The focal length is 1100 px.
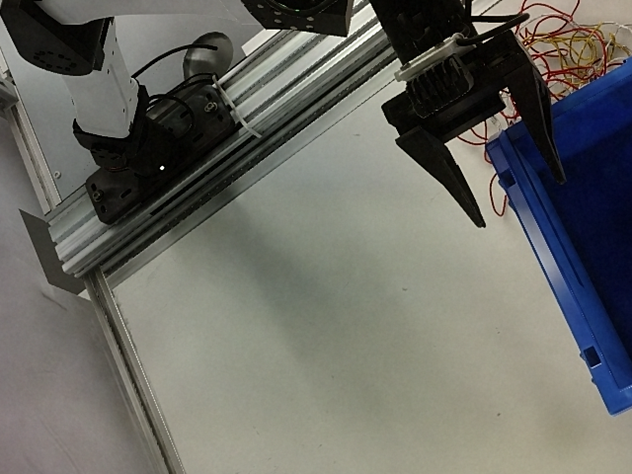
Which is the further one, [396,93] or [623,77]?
[396,93]

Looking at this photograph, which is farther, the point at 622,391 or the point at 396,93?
the point at 396,93

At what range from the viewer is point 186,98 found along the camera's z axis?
132.5 cm

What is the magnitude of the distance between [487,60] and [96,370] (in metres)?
0.705

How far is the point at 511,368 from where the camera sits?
1040 mm

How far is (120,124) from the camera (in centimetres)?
112.8

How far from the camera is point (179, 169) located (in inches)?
50.33

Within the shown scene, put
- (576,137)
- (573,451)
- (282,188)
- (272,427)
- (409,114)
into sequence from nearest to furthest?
(409,114), (576,137), (573,451), (272,427), (282,188)

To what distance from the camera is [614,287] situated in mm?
784

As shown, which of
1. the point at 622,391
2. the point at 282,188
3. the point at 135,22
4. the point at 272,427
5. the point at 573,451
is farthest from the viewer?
the point at 135,22

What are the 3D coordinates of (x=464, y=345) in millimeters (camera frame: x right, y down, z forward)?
(145, 106, 1070)

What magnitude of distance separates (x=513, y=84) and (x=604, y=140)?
5.71 inches

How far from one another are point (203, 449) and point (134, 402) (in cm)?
12.7

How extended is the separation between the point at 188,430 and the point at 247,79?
409 millimetres

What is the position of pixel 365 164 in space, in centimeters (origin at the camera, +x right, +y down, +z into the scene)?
(5.4, -7.9, 118.7)

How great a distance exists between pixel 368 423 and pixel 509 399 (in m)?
0.146

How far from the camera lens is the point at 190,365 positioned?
121.2 centimetres

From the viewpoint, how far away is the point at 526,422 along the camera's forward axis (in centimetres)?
101.7

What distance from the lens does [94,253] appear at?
131.9 cm

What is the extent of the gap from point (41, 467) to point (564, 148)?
57.8 cm

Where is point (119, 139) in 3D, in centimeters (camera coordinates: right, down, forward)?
(-20.5, -10.2, 115.4)

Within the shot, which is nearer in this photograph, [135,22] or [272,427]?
[272,427]

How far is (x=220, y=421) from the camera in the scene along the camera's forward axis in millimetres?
1172
